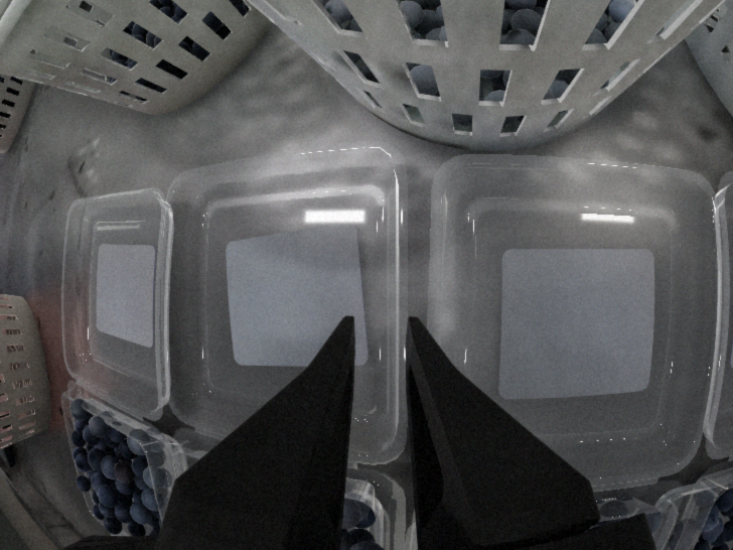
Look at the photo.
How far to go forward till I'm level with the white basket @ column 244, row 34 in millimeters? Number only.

108

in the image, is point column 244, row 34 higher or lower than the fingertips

higher

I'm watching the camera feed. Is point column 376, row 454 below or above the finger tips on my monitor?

below

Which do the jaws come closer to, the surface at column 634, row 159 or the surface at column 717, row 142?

surface at column 634, row 159

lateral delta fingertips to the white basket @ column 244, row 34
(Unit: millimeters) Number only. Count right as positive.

-71

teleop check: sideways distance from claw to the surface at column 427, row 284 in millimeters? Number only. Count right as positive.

18

